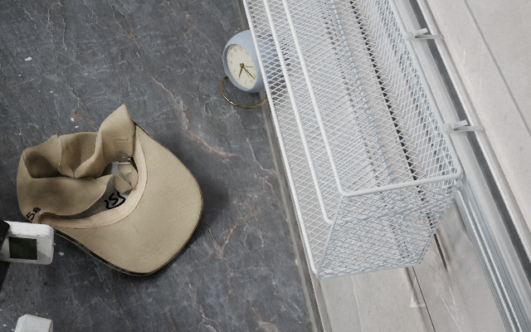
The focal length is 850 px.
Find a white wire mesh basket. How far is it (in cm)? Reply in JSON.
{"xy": [338, 222], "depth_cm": 67.3}
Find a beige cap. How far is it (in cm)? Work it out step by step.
Location: (153, 200)
Endpoints: (51, 137), (172, 259)
Span in the image = √((172 - 51)² + (259 - 137)²) = 172 px
Real span ≈ 21.7 cm
Depth = focal length · real span / span in the image = 850 · 21.7 / 172 = 107.2 cm
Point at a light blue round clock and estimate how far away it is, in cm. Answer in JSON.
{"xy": [237, 50], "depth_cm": 118.3}
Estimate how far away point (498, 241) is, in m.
0.618
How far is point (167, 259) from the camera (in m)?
1.049
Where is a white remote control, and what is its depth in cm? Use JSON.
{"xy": [22, 246], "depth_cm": 83.0}
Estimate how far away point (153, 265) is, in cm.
103.8
